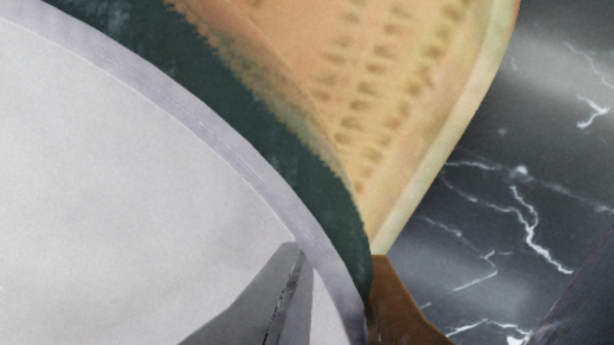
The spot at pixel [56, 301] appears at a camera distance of 21.4 centimeters.
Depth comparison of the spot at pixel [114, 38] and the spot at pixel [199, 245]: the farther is the spot at pixel [199, 245].
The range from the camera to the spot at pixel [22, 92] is 18.1 centimeters.
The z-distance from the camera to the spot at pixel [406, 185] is 24.3 centimeters.
